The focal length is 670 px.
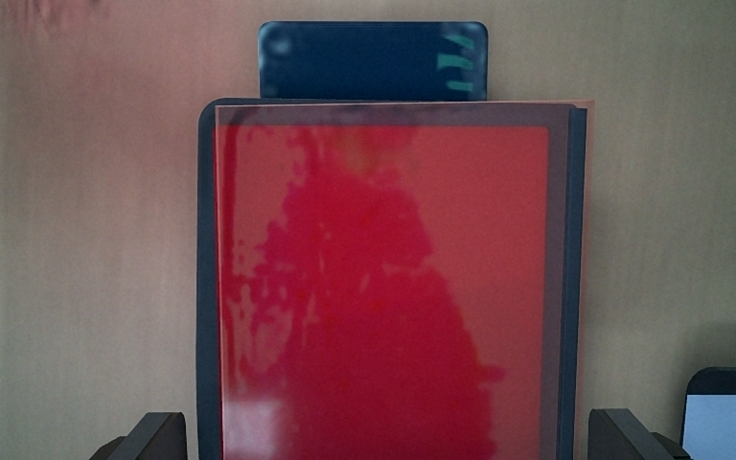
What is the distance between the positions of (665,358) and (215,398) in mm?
128

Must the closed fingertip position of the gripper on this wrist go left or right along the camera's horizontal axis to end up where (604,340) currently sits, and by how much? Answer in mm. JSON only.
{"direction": "right", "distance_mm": 64}

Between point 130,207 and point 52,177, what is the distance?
23 mm

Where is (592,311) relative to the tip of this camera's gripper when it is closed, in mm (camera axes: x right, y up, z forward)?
(60, 23, 44)

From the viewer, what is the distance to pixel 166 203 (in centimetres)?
19.0

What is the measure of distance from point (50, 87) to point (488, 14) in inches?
4.81

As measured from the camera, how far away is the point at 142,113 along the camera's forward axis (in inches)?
7.37

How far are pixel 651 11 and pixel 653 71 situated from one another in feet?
0.052

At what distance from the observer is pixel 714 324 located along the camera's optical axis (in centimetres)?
19.3

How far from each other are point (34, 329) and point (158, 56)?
86 mm

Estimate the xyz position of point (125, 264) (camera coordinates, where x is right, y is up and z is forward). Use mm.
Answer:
(-69, -10, 192)

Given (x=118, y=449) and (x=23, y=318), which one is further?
(x=23, y=318)

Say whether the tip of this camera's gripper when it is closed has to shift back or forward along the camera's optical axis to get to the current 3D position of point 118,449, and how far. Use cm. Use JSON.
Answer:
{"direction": "back", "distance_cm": 2.7}

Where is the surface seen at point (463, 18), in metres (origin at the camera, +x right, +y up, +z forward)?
(0.026, 0.058, 0.184)

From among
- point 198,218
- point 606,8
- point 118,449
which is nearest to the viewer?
point 118,449

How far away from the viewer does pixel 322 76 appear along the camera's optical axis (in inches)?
5.77

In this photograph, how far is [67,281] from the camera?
0.193m

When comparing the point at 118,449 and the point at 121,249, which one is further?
the point at 121,249

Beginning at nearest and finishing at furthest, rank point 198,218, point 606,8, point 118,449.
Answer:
point 118,449
point 198,218
point 606,8

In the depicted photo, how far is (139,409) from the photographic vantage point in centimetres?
19.7

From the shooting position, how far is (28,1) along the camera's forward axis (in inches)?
7.25

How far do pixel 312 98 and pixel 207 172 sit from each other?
0.028 meters

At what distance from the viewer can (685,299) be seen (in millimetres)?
192

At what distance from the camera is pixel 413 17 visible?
18.4cm

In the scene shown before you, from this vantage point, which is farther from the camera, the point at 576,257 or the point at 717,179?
the point at 717,179

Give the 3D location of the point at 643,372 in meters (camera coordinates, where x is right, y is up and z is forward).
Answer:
(0.079, -0.041, 0.194)

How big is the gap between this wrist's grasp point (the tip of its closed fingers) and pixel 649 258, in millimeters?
95
